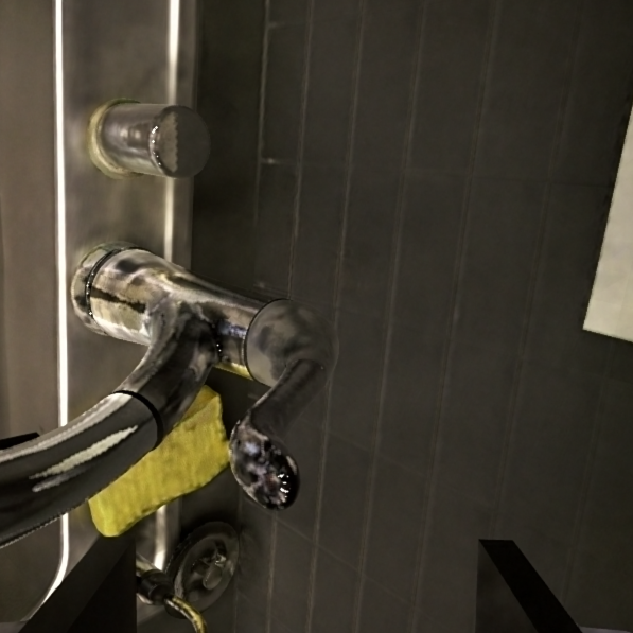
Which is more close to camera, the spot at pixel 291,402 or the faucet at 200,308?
the spot at pixel 291,402

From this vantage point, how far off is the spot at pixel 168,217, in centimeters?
42.4 cm

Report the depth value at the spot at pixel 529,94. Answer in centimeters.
32.2 cm

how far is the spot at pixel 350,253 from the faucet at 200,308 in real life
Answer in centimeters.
14.2 cm

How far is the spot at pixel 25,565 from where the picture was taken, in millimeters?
448 mm

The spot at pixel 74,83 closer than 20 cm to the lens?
no

